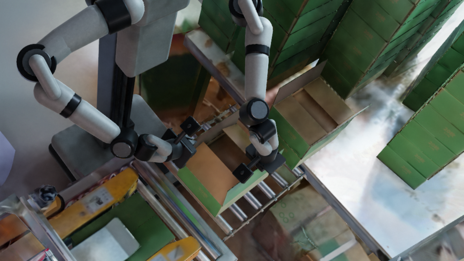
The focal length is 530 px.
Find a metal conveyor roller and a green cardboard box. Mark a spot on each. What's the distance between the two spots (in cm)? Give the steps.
Metal conveyor roller: at (173, 226), depth ≈ 167.9 cm
Green cardboard box: at (316, 108), depth ≈ 181.2 cm
Gap across the image ≈ 61.1 cm
Depth gap = 181.2 - 167.9 = 13.3 cm
Total distance = √(gap across the image² + depth gap²) = √(61.1² + 13.3²) = 62.5 cm
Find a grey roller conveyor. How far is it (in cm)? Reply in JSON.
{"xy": [288, 186], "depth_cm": 185.1}
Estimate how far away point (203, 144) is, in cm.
157.1
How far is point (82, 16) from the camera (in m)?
1.26
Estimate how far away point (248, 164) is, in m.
1.42
